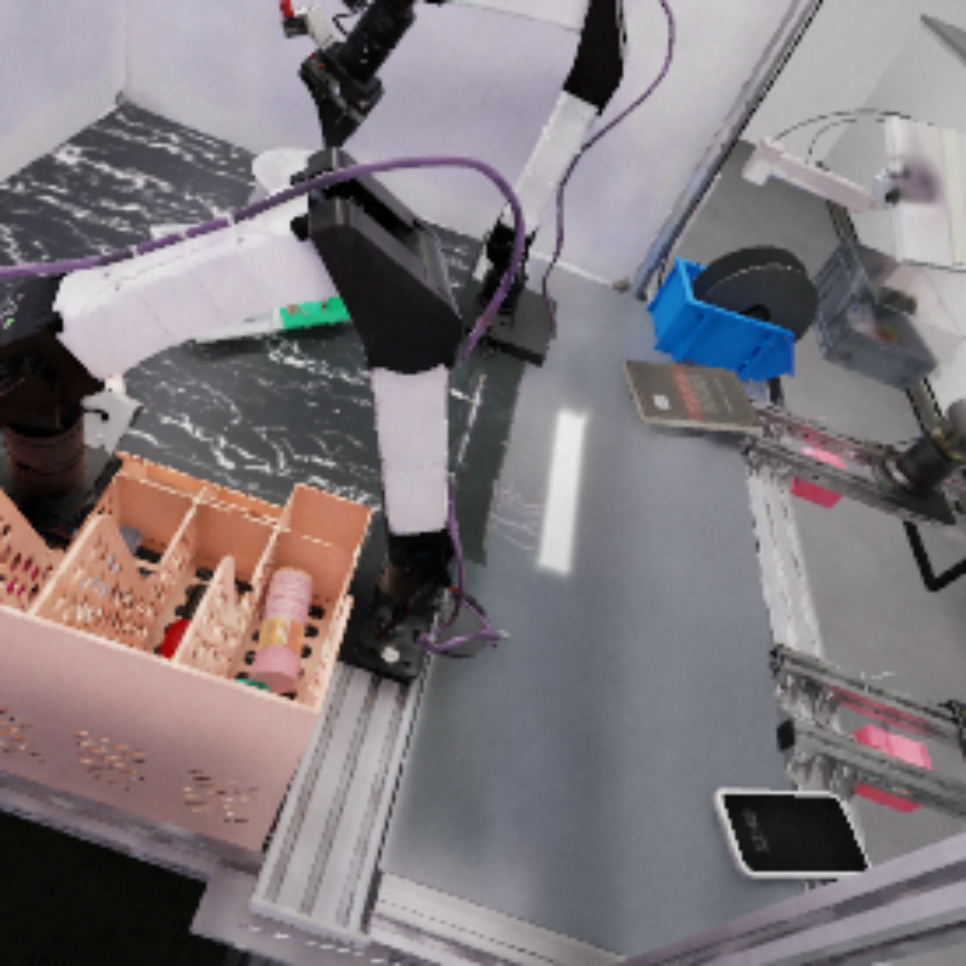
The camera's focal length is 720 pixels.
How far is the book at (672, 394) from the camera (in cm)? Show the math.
Physical size ≈ 20.3 cm
Edge pixels: (630, 391), (751, 402)
Size in the image = √((751 − 630)² + (402 − 391)²) = 121 px
Distance = focal length × physical size ÷ size in the image = 720 × 20.3 ÷ 121 = 120.8 cm
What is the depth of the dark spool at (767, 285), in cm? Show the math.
Physical size ≈ 18.8 cm
Edge pixels: (711, 262), (818, 307)
Size in the image = √((818 − 711)² + (307 − 262)²) = 116 px
Distance = focal length × physical size ÷ size in the image = 720 × 18.8 ÷ 116 = 116.7 cm
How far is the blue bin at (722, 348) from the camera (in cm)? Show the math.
Physical size ≈ 28.2 cm
Edge pixels: (657, 294), (794, 376)
Size in the image = √((794 − 657)² + (376 − 294)²) = 160 px
Distance = focal length × physical size ÷ size in the image = 720 × 28.2 ÷ 160 = 126.9 cm
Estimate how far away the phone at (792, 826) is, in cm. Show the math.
Physical size ≈ 8.7 cm
Edge pixels: (792, 791), (792, 878)
Size in the image = 878 − 791 = 87 px
Distance = focal length × physical size ÷ size in the image = 720 × 8.7 ÷ 87 = 72.0 cm
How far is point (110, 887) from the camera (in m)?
0.805
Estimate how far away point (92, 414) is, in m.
0.643
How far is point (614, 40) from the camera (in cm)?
86.6
